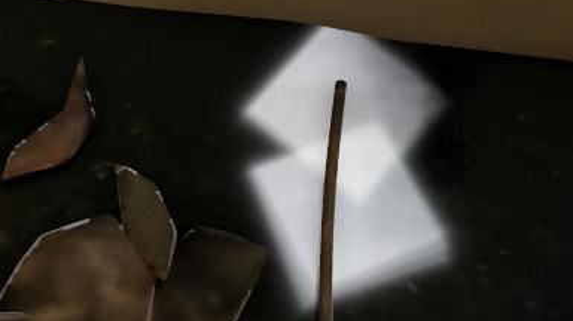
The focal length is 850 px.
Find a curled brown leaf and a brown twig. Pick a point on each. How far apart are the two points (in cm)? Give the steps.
Curled brown leaf: at (58, 147), depth ≈ 29.1 cm
Brown twig: at (325, 248), depth ≈ 28.5 cm
Gap in the image plane ≈ 9.6 cm
Depth gap = 29.1 - 28.5 = 0.6 cm
Distance = sqrt(gap in the image plane^2 + depth gap^2) = sqrt(9.6^2 + 0.6^2) = 9.6 cm
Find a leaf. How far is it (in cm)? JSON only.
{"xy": [95, 275], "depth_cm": 25.7}
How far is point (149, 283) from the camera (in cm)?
26.2
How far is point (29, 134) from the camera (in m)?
0.300
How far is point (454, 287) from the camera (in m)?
0.287
